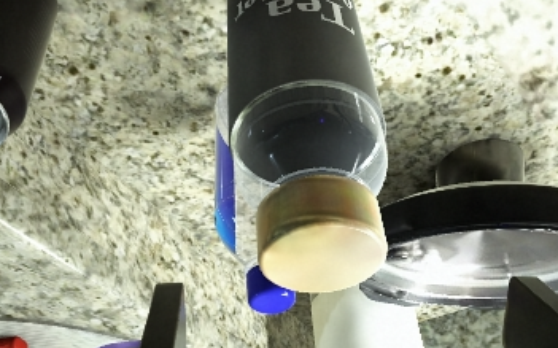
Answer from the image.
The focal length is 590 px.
The range from the camera to pixel (x=369, y=45) is 432 mm.
In this image, the depth of pixel (x=277, y=291) is roughly 338 mm.
Measured from the camera, the closer of pixel (x=363, y=83) and pixel (x=538, y=237) is pixel (x=363, y=83).
